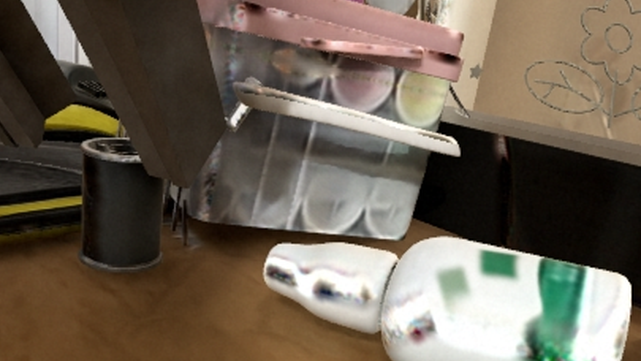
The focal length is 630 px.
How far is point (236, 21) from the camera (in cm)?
17.7
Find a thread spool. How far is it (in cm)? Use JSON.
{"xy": [117, 190], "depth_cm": 17.0}
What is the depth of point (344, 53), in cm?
19.0
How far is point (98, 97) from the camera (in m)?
0.34
